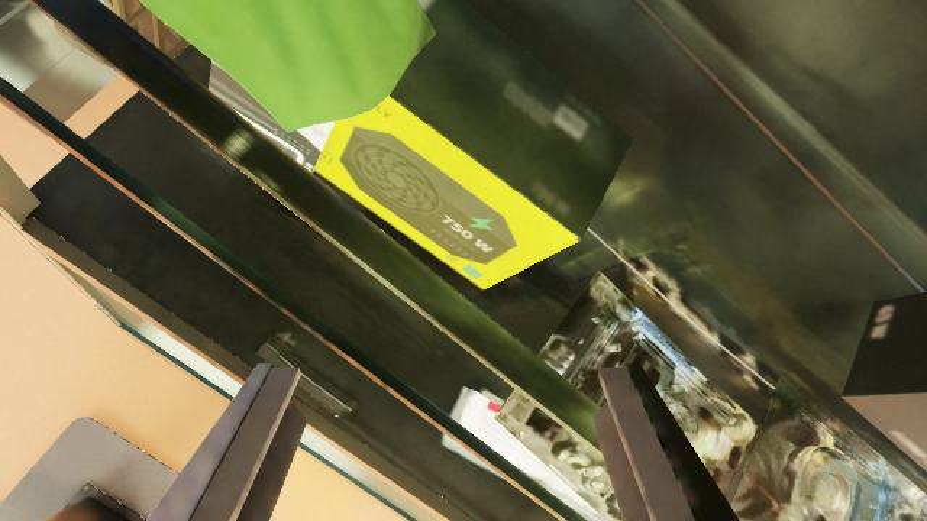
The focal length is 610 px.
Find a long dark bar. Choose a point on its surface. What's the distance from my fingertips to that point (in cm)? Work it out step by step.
Where the fingertips would meet: at (450, 364), depth ≈ 18.8 cm
Long dark bar: at (280, 353), depth ≈ 73.5 cm
Forward = object depth - fingertip depth = 73.5 - 18.8 = 54.7 cm
Right of the fingertips ≈ -21.6 cm
Down from the fingertips ≈ 8.0 cm
Straight-line distance = √(forward² + right² + down²) = √(54.7² + (-21.6)² + 8.0²) = 59.4 cm
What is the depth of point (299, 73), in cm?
27.8
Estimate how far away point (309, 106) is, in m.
0.285
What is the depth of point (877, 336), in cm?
38.4
